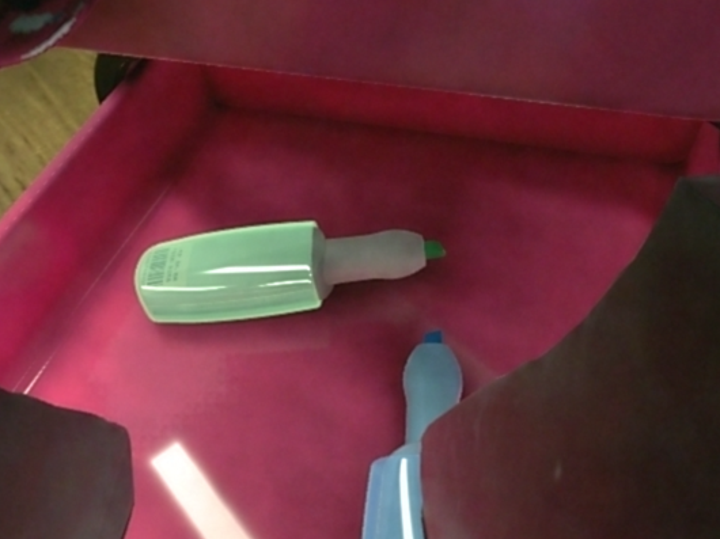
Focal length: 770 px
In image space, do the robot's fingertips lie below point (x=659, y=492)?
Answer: no
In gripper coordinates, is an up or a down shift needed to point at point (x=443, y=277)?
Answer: down
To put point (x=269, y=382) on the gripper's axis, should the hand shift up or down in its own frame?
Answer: down
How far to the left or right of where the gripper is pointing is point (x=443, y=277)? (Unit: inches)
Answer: right by 1.5
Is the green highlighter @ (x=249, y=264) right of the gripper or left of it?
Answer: left
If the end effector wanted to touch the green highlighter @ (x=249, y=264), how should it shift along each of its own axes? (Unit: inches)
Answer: left by 0.5, then down by 0.9, then forward by 3.7
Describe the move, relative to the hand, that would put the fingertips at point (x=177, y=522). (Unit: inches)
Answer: left by 1.0, then down by 2.5, then forward by 1.9
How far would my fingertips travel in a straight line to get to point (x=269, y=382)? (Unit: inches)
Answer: 3.6
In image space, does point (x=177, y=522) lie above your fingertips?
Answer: no
